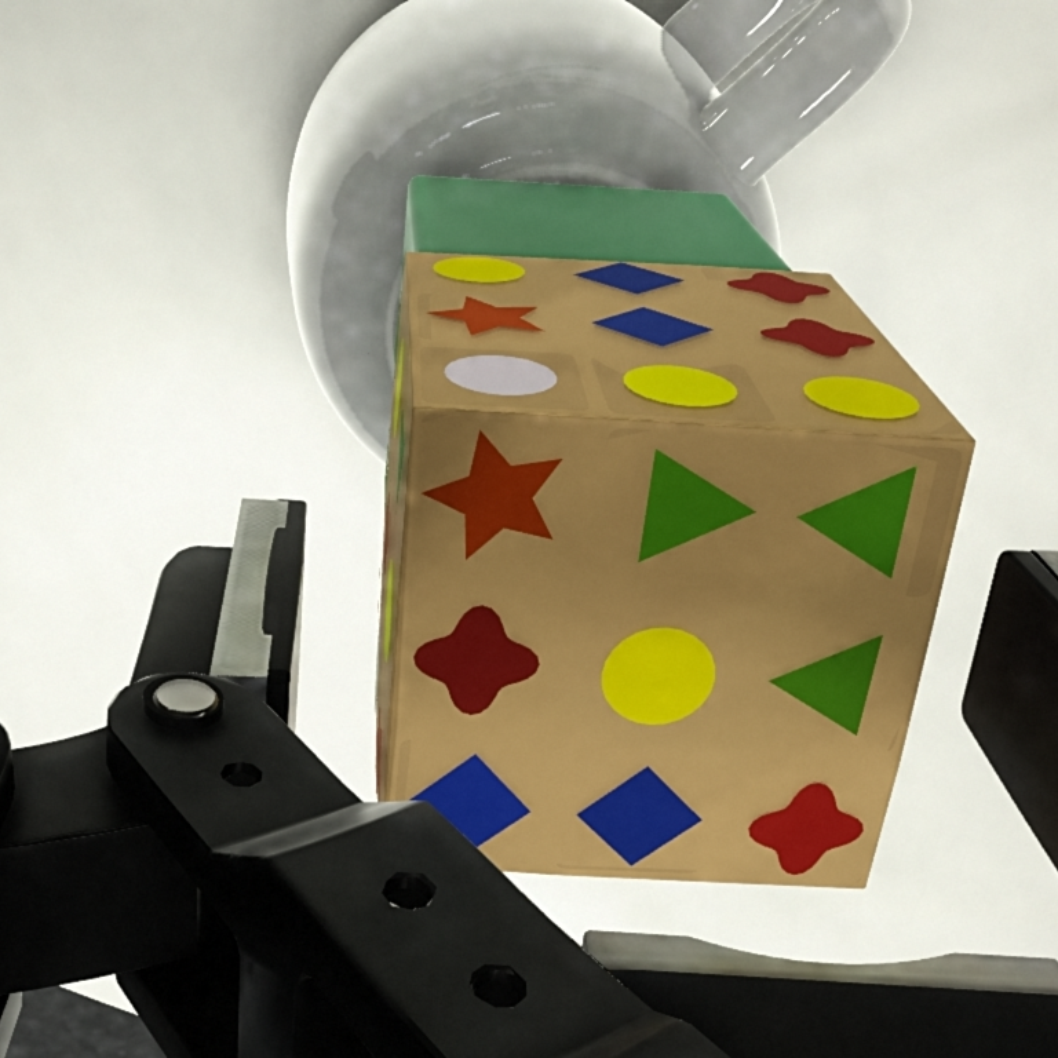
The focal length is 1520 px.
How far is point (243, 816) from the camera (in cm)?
10.4
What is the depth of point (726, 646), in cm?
15.1
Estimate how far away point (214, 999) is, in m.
0.116
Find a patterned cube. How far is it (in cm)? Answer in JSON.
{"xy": [587, 486], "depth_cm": 14.4}
